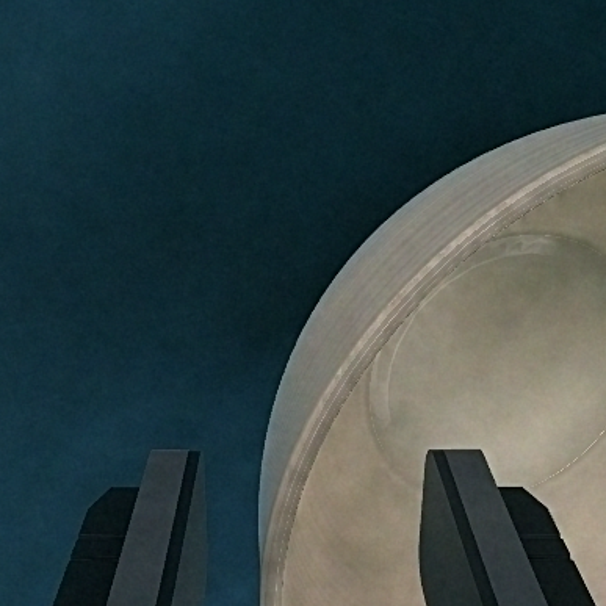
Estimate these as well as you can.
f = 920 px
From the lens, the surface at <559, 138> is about 11.2 centimetres away.
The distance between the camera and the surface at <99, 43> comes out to 13.8 centimetres.
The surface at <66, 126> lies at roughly 14.1 centimetres from the camera.
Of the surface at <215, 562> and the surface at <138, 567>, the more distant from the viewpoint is the surface at <215, 562>.
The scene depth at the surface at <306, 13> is 14.4 centimetres.
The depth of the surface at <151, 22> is 13.8 centimetres.
